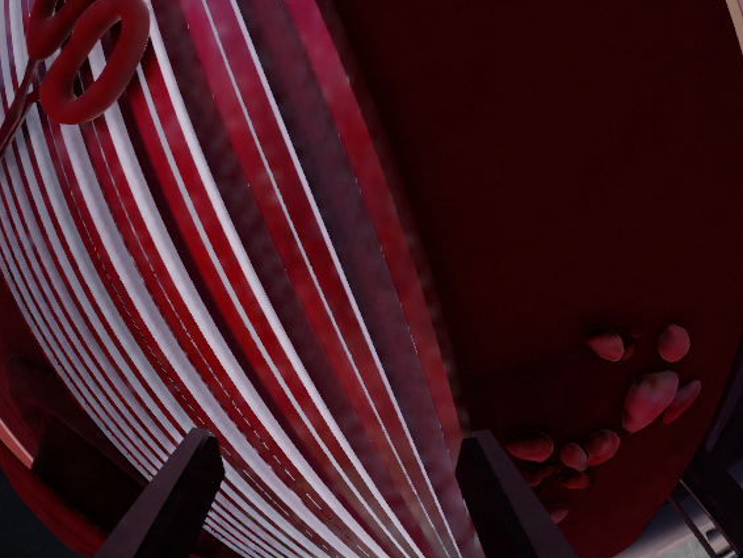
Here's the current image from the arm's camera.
The red handled scissors located at (42, 38) is on the left or the right of the end effector? left
In the wrist image, what vertical offset does the red handled scissors located at (42, 38) have from the end effector's pointing axis (millimetres)? up: 120 mm
Left or right of the gripper: the long ribbed slab located at (200, 116)? left
how much left or right till im lined up with the point at (173, 8)
Use millimetres. left: 52 mm
